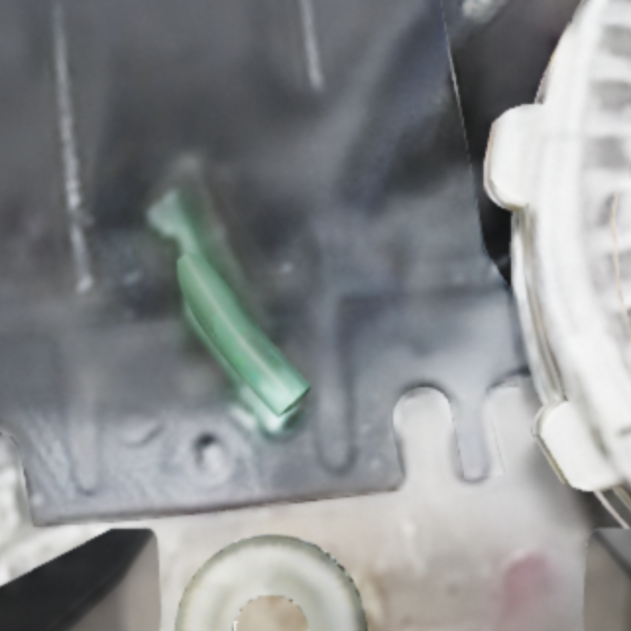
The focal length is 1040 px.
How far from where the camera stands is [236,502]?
160 millimetres

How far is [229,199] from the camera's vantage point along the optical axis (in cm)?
15.4

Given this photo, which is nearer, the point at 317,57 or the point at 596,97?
the point at 596,97

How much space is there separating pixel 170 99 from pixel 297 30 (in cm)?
2.2

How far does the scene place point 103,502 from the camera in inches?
6.34

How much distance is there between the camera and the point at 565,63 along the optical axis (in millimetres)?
132

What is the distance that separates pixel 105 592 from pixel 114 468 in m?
0.082

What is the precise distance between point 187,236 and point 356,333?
29 mm

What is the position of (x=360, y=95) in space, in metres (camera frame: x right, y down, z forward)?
(0.007, -0.033, 0.157)

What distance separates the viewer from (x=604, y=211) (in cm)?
12.9

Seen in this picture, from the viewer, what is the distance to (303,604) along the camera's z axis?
0.157 m

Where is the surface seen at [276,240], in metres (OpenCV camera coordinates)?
(-0.006, -0.011, 0.156)

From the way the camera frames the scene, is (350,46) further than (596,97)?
Yes

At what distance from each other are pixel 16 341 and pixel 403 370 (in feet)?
0.193

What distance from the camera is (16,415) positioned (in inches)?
6.32

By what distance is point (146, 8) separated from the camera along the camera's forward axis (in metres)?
0.159
